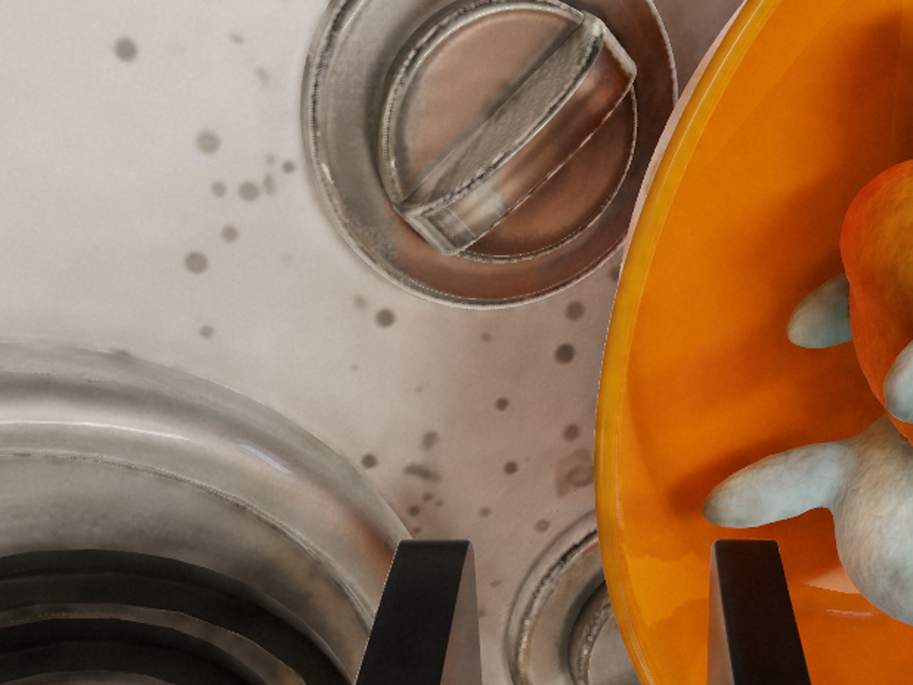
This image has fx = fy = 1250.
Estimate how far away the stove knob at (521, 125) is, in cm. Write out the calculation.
Physical size ≈ 3.6 cm
Endpoints: (373, 125), (636, 125)
Size in the image = 636 - 373 = 263 px
Depth = focal length · physical size / size in the image = 1250 · 3.6 / 263 = 17.1 cm
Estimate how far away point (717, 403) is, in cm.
19.1
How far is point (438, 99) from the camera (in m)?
0.16
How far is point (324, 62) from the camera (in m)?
0.16
